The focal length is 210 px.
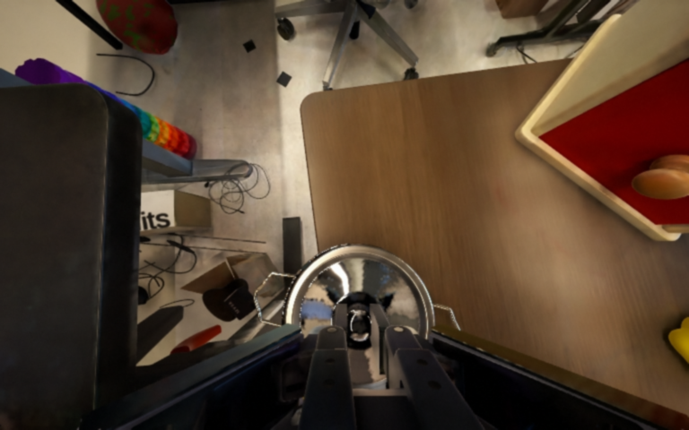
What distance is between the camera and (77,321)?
3.71 inches

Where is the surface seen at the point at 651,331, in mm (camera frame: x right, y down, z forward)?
(247, 94, 165)

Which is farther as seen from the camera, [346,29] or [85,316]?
[346,29]

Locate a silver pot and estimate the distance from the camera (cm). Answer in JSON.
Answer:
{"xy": [292, 276], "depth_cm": 14.6}

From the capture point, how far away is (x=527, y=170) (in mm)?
179

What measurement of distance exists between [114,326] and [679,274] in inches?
15.57

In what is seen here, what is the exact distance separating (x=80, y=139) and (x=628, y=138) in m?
0.317

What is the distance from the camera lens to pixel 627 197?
16.2cm

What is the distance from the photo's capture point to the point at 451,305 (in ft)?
0.549

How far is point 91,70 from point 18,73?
67.4cm

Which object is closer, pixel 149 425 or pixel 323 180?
pixel 149 425

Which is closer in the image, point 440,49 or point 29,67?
point 29,67

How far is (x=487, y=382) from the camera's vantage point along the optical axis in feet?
0.243

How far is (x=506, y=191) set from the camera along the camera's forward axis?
0.177 metres

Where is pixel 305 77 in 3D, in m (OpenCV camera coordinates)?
(-0.178, -0.627, 0.935)

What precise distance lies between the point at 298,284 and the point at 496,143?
204 millimetres

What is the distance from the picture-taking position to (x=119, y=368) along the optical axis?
101 mm

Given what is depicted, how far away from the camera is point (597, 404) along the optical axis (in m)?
0.050
